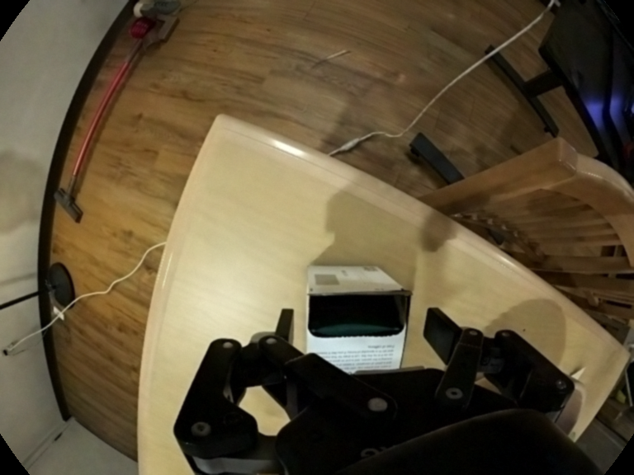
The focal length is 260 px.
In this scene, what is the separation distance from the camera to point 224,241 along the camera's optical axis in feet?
0.785

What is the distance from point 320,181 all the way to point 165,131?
1.046 metres

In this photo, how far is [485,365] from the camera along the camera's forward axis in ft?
0.330

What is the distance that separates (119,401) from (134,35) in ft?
6.983

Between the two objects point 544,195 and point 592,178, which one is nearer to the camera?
point 592,178

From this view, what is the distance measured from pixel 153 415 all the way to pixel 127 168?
1094 millimetres

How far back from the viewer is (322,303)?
24.8 cm

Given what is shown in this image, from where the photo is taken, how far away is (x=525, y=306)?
0.260 meters

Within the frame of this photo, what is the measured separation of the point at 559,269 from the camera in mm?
418

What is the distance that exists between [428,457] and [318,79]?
3.700ft

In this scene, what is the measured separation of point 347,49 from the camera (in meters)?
0.906

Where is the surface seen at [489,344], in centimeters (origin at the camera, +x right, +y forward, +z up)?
(8.8, 10.3, -5.5)

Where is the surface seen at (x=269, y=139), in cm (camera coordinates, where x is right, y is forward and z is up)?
(-4.5, 23.1, 9.4)

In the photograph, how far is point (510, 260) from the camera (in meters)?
0.254

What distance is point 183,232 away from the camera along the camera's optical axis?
0.777 ft

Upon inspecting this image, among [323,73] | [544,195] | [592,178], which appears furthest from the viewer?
[323,73]

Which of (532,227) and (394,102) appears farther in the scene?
(394,102)
